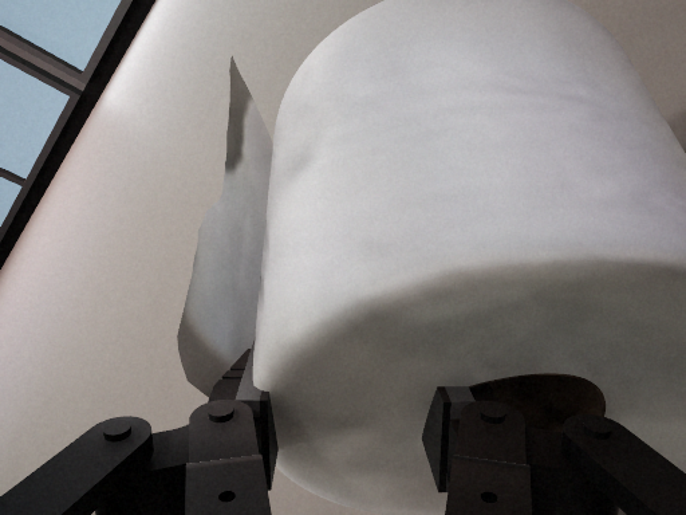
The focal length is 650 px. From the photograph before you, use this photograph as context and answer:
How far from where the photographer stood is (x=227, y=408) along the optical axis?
12.5cm

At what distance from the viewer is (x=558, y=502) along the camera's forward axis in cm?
12.1

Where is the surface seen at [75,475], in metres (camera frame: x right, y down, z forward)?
(-0.044, 0.036, 0.109)

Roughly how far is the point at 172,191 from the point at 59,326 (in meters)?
0.482

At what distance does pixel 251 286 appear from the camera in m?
0.176

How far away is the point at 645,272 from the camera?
11.0cm

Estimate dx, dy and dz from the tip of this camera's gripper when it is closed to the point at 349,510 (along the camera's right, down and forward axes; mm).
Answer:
(1, 76, 108)

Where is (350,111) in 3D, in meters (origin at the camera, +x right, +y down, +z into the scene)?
(0.002, -0.034, 0.153)

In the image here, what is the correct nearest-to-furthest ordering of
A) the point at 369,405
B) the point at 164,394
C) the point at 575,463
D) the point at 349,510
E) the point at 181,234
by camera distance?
1. the point at 575,463
2. the point at 369,405
3. the point at 349,510
4. the point at 164,394
5. the point at 181,234

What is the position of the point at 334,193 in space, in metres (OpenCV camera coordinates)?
(-0.002, -0.013, 0.138)

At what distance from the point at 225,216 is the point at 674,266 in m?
0.110

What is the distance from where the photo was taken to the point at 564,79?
144 millimetres

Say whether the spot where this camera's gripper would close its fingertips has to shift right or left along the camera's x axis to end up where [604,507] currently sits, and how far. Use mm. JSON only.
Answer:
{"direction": "right", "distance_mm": 46}

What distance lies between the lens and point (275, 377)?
13.2cm

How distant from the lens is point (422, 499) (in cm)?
17.9

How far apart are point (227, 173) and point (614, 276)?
11.2 centimetres

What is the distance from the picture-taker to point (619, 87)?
152mm

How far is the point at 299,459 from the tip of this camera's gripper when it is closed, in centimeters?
2.4

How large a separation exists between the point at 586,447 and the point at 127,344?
0.663m

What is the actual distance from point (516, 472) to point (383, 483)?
74mm

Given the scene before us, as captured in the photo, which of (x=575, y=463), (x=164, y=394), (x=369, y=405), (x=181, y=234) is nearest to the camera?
(x=575, y=463)

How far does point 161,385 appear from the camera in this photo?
0.555m

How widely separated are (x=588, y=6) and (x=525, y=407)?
200 millimetres

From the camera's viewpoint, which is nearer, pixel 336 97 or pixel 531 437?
pixel 531 437

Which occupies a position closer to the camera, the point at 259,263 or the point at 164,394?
the point at 259,263

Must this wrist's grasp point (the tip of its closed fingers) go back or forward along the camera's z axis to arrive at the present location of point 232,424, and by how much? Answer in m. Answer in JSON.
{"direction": "back", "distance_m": 0.043}

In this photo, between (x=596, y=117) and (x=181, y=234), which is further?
(x=181, y=234)
